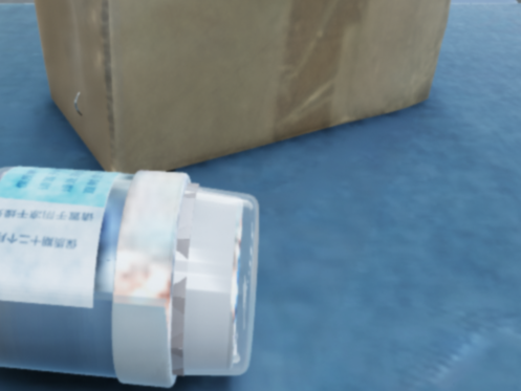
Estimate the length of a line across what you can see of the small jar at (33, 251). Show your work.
Physical size: about 6.2 cm
Edges: (23, 368), (41, 167)
Size in the image = sqrt((41 - 23)^2 + (368 - 167)^2) = 202 px
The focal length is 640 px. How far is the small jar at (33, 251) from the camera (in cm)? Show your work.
Distance from the camera = focal length * physical size / size in the image = 640 * 6.2 / 202 = 19.6 cm
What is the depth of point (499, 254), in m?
0.277
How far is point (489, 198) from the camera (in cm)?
31.6
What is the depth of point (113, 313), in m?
0.176
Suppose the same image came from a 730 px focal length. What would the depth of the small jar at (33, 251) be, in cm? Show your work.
Distance from the camera = focal length * physical size / size in the image = 730 * 6.2 / 202 = 22.4 cm
